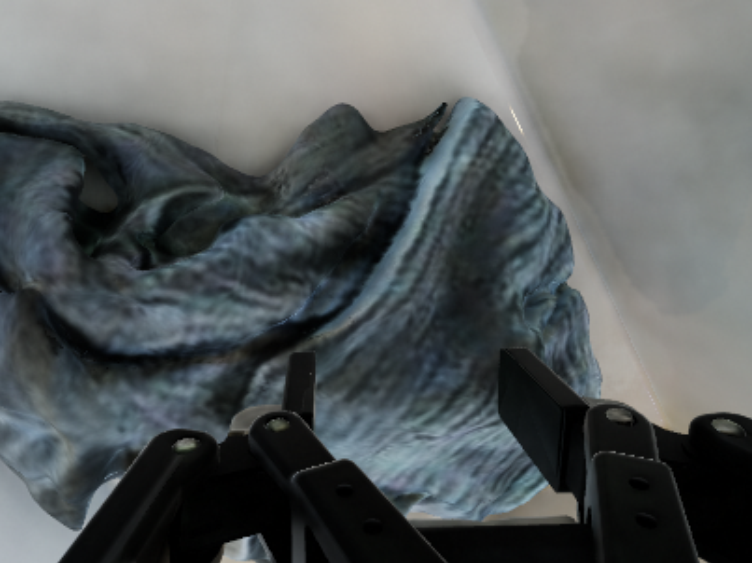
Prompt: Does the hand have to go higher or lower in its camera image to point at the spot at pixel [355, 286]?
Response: up

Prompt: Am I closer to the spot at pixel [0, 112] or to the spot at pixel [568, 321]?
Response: spot at pixel [568, 321]

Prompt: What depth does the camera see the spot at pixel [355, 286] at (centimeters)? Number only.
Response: 19.8

